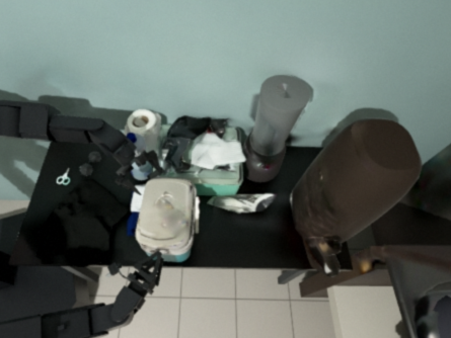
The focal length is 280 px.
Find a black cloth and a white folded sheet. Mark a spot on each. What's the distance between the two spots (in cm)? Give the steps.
Black cloth: pixel (97, 206), depth: about 106.2 cm
White folded sheet: pixel (211, 146), depth: about 107.2 cm
Gap across the image: about 48.2 cm
Depth gap = 107.2 - 106.2 = 1.0 cm
Total distance = sqrt(gap across the image^2 + depth gap^2) = sqrt(48.2^2 + 1.0^2) = 48.2 cm
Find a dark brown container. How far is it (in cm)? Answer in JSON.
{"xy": [334, 196], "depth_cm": 81.6}
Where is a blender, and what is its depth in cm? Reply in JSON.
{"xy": [293, 98], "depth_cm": 84.1}
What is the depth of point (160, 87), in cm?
100.0
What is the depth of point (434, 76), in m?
0.957
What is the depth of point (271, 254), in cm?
103.6
